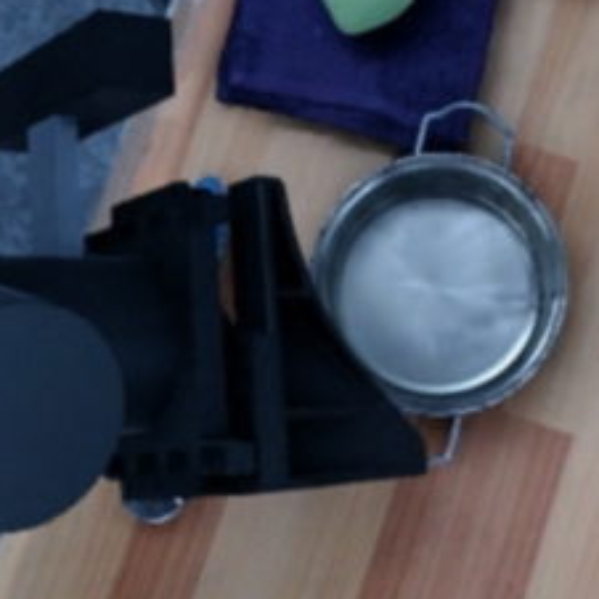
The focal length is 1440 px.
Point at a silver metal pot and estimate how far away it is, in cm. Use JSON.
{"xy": [454, 274], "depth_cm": 57.6}
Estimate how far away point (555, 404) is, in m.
0.57
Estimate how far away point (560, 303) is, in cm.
54.5
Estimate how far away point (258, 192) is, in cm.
46.2
